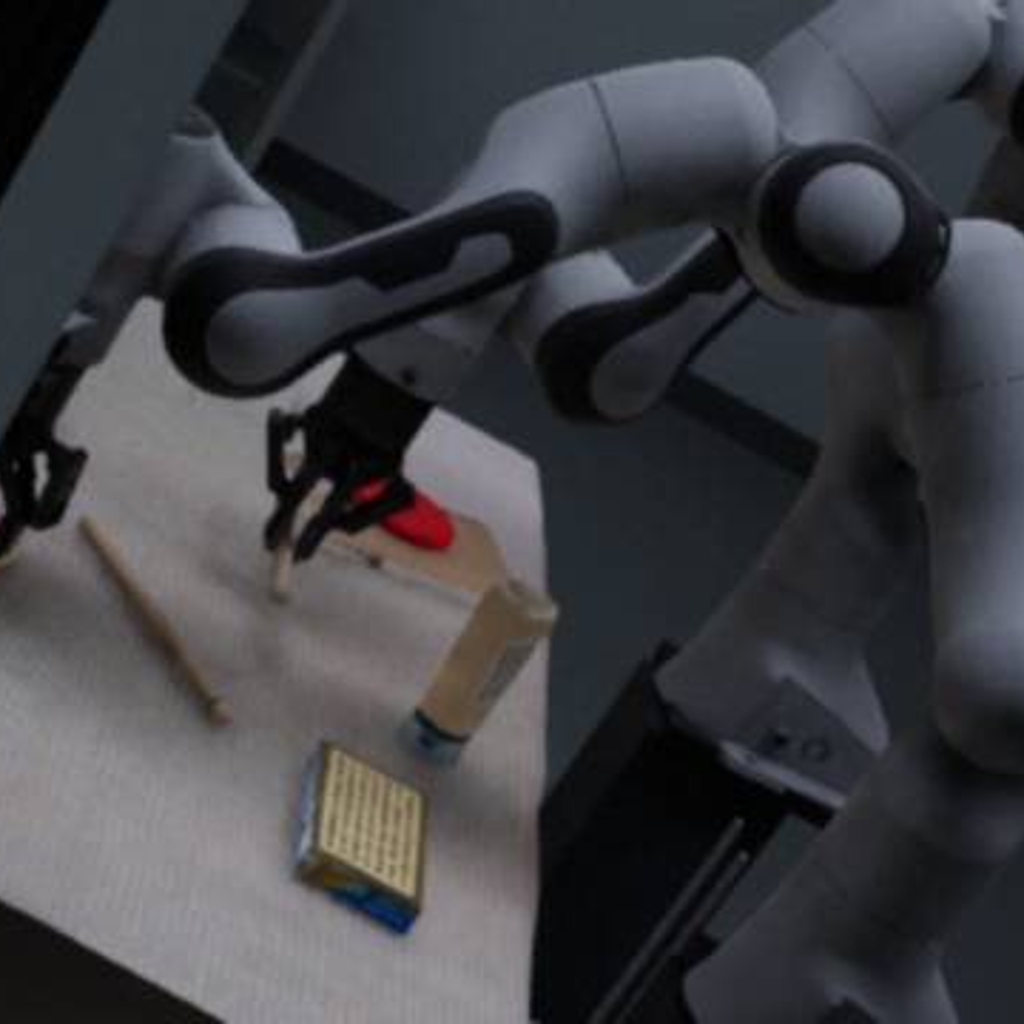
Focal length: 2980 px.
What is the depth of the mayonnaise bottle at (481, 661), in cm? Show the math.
True size ≈ 12.7 cm
Edges: (435, 726), (536, 586)
Size in the image = sqrt((536 - 435)^2 + (726 - 586)^2) = 173 px
Distance from the camera = focal length * true size / size in the image = 2980 * 12.7 / 173 = 218.8 cm
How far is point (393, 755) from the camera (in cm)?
218.6
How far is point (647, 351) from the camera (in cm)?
210.5
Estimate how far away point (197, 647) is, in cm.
217.0
